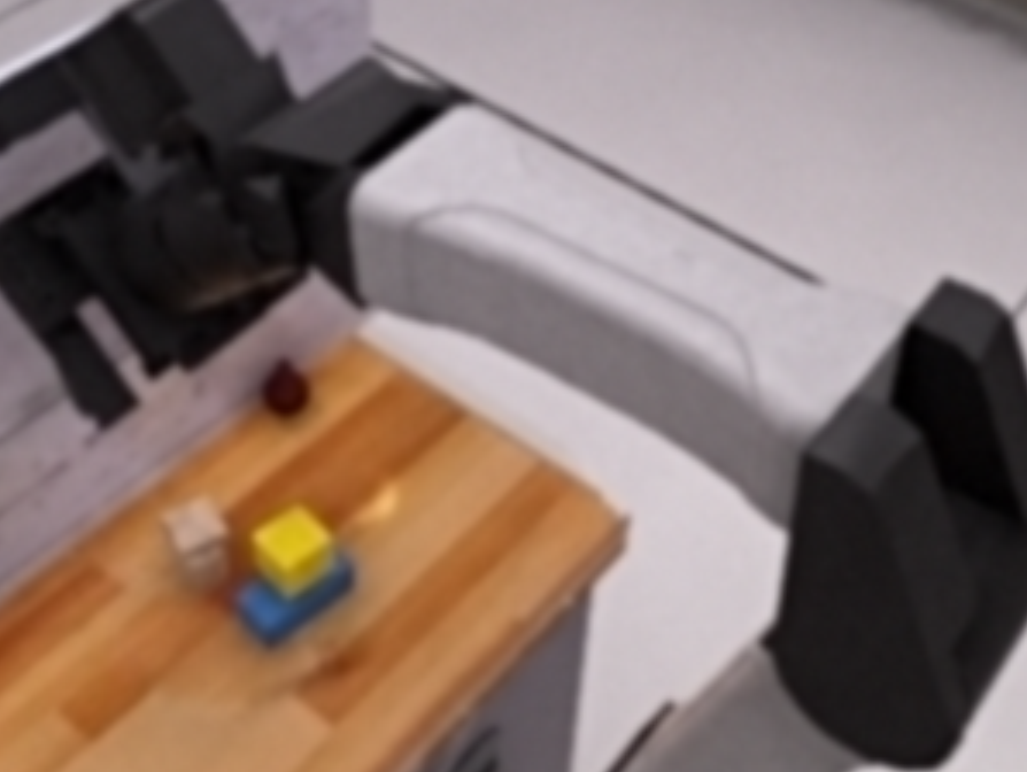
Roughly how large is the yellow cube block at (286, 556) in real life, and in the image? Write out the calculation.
Physical span ≈ 4.2 cm
Opposite edges: (263, 572), (325, 531)
Span in pixels = √((325 - 263)² + (572 - 531)²) = 74 px
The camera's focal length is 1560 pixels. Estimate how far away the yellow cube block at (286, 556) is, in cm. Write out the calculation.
Depth = focal length · physical span / span in pixels = 1560 · 4.2 / 74 = 88.5 cm
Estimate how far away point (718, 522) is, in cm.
189.7
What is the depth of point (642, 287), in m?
0.485
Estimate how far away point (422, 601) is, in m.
0.927
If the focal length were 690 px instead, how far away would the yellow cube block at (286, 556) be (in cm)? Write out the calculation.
Depth = focal length · physical span / span in pixels = 690 · 4.2 / 74 = 39.2 cm
